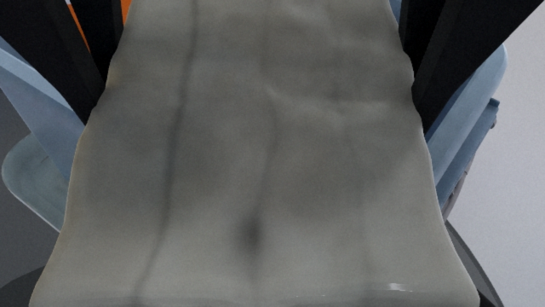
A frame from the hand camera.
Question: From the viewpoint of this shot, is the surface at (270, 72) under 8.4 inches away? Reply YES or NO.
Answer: YES

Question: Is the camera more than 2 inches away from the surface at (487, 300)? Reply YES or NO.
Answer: YES

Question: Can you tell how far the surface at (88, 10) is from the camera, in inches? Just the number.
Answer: 6.2

